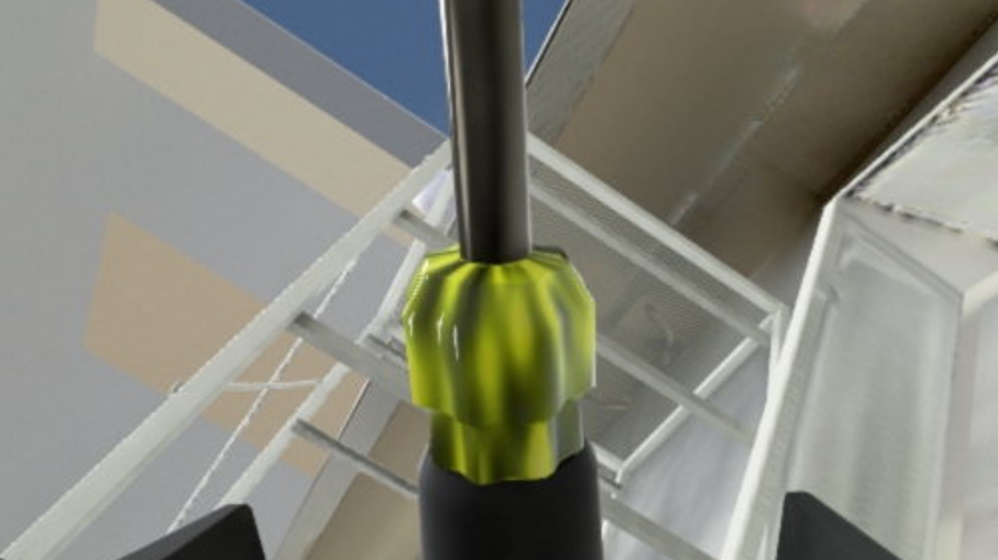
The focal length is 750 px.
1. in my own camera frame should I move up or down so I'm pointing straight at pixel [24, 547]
Down.
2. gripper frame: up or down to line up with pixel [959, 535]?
Down.
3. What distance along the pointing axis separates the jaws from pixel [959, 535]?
18.2 centimeters.
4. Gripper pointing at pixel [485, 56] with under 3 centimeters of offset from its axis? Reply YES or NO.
NO.
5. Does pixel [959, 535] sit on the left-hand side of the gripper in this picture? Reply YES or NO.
NO.
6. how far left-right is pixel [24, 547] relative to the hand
19.3 centimeters left.
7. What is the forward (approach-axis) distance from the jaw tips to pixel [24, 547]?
12.3 centimeters.
